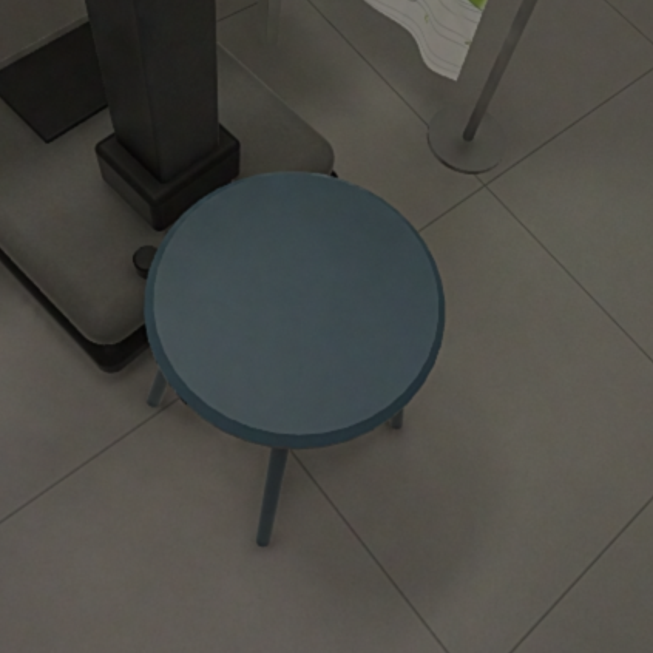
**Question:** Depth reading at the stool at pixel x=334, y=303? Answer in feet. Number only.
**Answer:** 2.7

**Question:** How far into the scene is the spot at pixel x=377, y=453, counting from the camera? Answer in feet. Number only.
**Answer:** 4.1

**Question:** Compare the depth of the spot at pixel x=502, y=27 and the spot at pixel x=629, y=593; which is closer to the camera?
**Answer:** spot at pixel x=629, y=593

